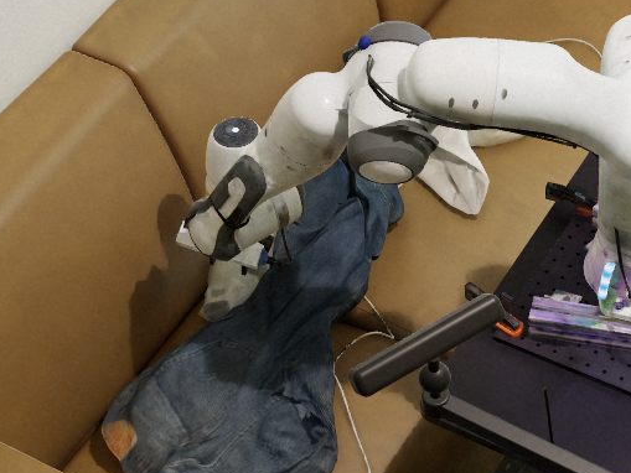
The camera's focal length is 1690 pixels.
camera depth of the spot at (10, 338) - 2.5 metres
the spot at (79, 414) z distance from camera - 2.7 metres
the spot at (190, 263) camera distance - 2.9 metres
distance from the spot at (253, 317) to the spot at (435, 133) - 0.5 metres
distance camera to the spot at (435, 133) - 2.9 metres
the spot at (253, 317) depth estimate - 2.8 metres
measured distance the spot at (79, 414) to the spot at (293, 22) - 0.8 metres
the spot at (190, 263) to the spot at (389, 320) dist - 0.4 metres
